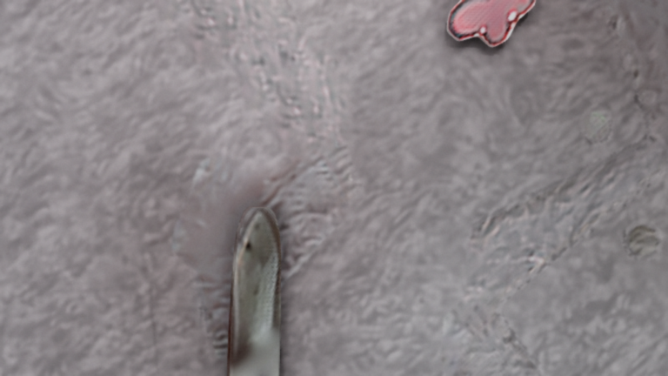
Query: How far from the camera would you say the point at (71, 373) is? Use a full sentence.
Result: The range from the camera to the point at (71, 373) is 10.7 centimetres.
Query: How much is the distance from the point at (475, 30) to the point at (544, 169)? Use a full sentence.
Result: The point at (475, 30) and the point at (544, 169) sit about 2.3 centimetres from each other.
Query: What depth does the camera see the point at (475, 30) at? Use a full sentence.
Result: The point at (475, 30) is at a depth of 10.3 centimetres.
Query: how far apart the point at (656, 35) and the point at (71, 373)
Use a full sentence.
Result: The actual distance between the point at (656, 35) and the point at (71, 373) is close to 10.1 centimetres.
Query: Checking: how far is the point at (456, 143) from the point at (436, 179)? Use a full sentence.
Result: Going straight from the point at (456, 143) to the point at (436, 179) covers 0.6 centimetres.
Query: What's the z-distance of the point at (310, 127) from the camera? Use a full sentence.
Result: The point at (310, 127) lies at roughly 10.6 centimetres from the camera.
